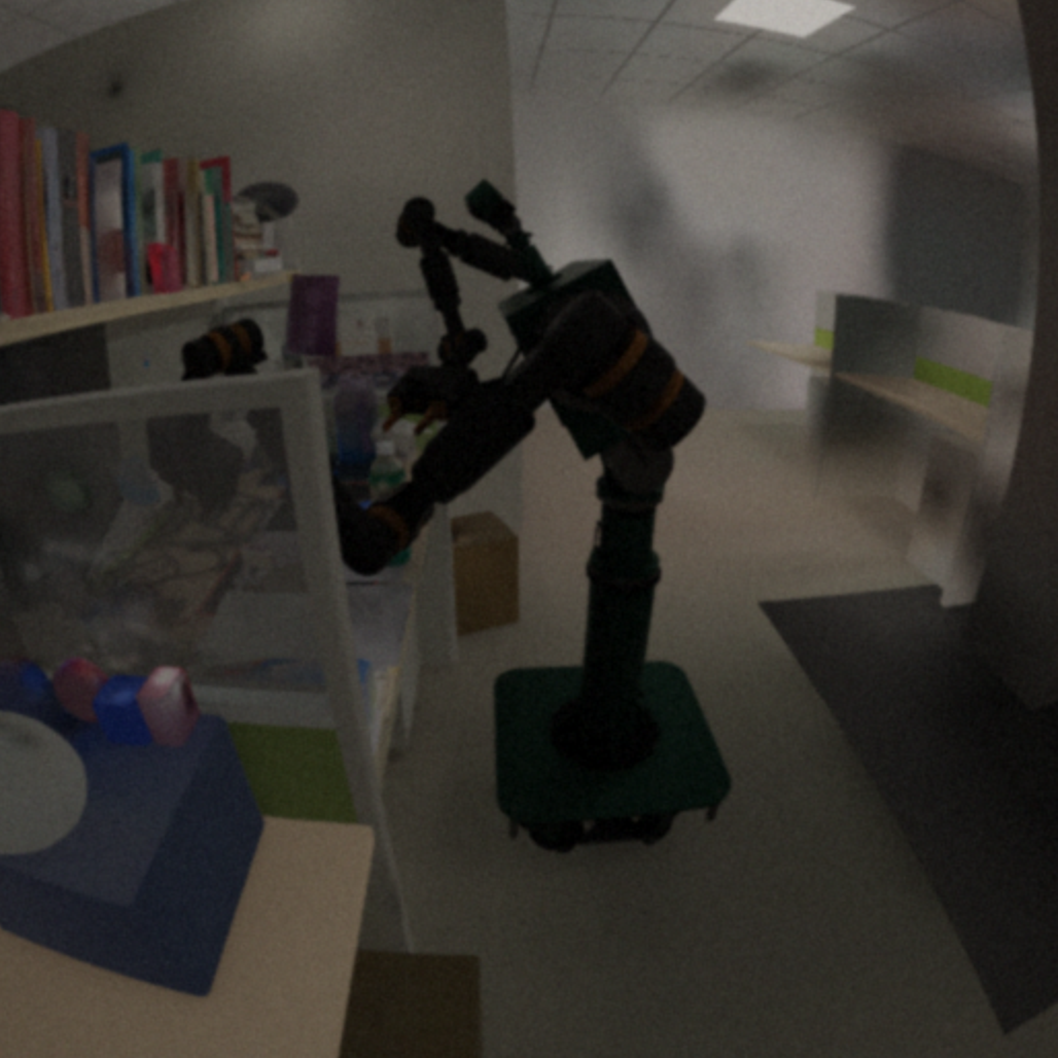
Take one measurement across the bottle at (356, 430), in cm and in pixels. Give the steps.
Real size ≈ 19.6 cm
Endpoints: (355, 389), (358, 464)
Size in the image = √((358 - 355)² + (464 - 389)²) = 75 px
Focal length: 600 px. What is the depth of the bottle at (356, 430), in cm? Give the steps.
Depth = focal length × real size / size in the image = 600 × 19.6 / 75 = 156.8 cm
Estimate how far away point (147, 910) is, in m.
0.299
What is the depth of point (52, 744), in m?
0.337
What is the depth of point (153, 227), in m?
0.814
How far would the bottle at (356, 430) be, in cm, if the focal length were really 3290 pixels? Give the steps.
Depth = focal length × real size / size in the image = 3290 × 19.6 / 75 = 859.8 cm
